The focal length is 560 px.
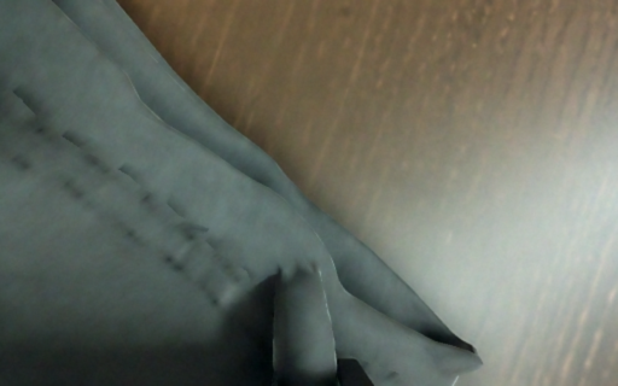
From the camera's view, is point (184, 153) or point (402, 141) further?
point (402, 141)

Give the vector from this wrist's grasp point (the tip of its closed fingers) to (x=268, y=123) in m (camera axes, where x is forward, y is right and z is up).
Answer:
(0.023, -0.008, 0.049)

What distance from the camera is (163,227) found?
8.9 cm

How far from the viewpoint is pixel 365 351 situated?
0.337 ft

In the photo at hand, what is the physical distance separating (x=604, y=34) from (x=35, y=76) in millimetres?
124

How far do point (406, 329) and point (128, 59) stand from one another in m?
0.072

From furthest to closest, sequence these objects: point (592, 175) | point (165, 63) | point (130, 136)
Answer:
point (592, 175), point (165, 63), point (130, 136)

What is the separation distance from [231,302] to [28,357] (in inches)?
1.32

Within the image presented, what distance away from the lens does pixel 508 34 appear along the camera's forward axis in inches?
5.10

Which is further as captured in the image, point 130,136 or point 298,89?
point 298,89

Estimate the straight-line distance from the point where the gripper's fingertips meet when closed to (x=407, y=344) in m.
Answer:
0.023

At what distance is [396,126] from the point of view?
125 millimetres

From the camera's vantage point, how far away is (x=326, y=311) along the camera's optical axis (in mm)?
90

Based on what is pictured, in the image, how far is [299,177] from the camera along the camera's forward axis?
12.2 centimetres

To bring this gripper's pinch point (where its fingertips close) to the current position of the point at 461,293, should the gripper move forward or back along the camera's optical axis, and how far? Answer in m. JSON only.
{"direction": "forward", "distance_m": 0.033}

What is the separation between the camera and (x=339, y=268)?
116mm

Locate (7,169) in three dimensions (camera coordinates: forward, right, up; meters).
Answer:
(0.083, -0.045, 0.004)

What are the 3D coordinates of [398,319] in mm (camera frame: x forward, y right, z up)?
(119, 19, -27)

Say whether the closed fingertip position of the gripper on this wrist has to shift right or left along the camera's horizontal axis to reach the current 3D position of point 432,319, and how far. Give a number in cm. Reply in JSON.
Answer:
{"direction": "right", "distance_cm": 2.8}

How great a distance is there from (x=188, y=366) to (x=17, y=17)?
0.201 feet

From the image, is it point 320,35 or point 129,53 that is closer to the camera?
point 129,53

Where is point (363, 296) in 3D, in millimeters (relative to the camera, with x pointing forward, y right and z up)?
(116, 11, -22)

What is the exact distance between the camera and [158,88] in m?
0.102

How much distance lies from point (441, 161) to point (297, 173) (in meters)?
0.033

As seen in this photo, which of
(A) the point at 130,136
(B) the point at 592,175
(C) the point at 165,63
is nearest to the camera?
(A) the point at 130,136

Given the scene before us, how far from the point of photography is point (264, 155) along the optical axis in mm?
115
